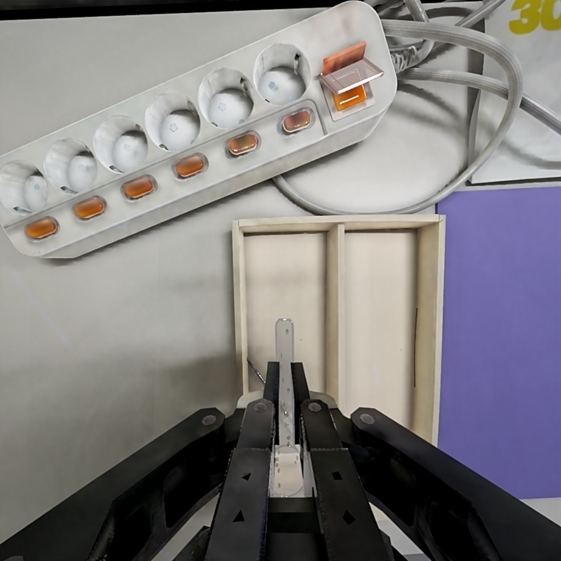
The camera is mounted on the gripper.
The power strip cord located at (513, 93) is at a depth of 15.9 centimeters.
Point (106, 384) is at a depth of 21.4 centimeters.
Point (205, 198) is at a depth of 17.8 centimeters.
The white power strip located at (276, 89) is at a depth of 16.5 centimeters.
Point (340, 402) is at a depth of 19.2 centimeters.
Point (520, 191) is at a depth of 20.2 centimeters.
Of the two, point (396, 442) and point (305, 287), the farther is point (305, 287).
